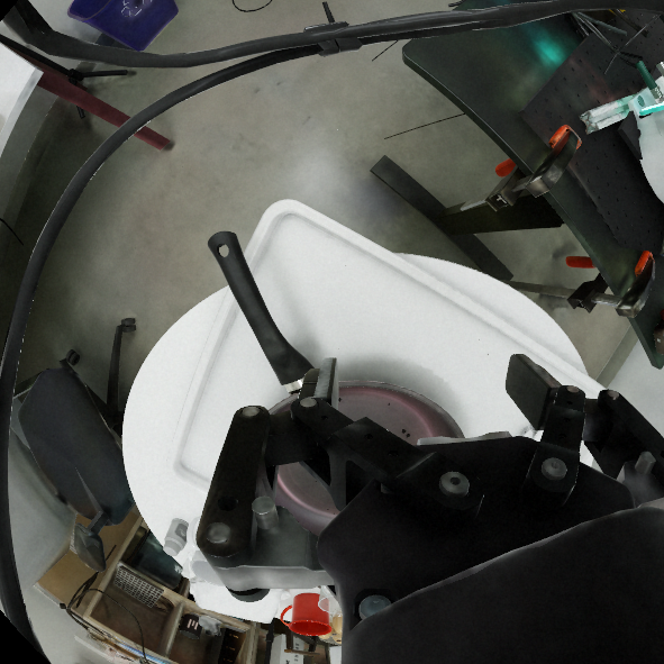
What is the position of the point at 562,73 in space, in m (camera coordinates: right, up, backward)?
(0.257, 0.300, -0.220)

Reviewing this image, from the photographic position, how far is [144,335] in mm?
1173

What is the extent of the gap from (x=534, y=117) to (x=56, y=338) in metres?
1.853

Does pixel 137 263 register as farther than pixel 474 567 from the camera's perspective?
Yes

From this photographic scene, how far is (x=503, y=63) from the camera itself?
9.43 inches

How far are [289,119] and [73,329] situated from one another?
129.1cm

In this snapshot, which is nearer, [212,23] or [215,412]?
[215,412]

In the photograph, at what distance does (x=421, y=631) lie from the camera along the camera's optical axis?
0.027 meters

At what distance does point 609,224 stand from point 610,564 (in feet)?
1.405

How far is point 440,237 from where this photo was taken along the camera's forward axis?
104.9 cm

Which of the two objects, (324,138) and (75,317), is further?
(75,317)

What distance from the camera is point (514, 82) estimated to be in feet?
0.805

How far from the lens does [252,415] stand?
101 mm

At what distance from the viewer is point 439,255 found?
1065 millimetres

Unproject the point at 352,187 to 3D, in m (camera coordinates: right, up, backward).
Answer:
(0.060, 0.486, -1.018)

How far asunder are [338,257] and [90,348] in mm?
1391

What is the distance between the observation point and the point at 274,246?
379 mm
